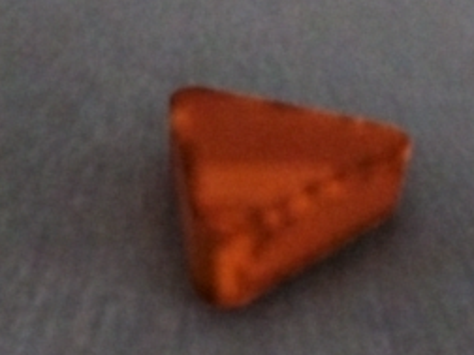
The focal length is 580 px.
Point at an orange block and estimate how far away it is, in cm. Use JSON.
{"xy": [241, 216], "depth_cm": 6.7}
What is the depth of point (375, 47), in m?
0.171
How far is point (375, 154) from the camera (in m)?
0.084
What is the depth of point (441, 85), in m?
0.150
